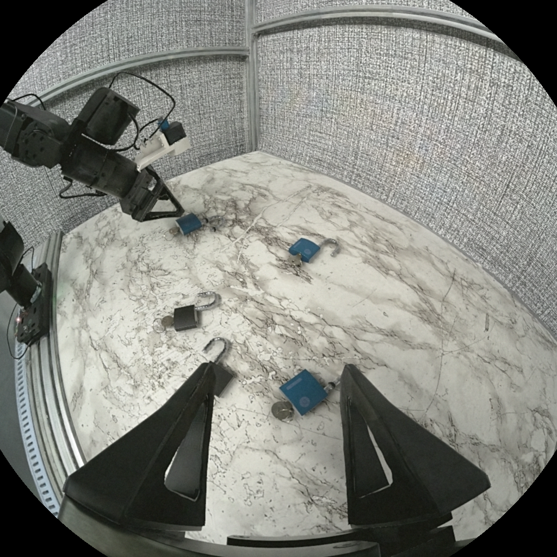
Input: Which is the closer of the two, the grey key at (284, 413) or the blue padlock at (306, 253)?
Output: The grey key.
Input: Which is the closer of the two, the spot at (183, 297) or the spot at (407, 128)?
Output: The spot at (183, 297).
Input: Which is the closer of the two, the spot at (339, 313) or the spot at (280, 29)?
Output: The spot at (339, 313).
Input: Which is the closer of the two, the spot at (328, 76) or the spot at (206, 358)?
Output: The spot at (206, 358).
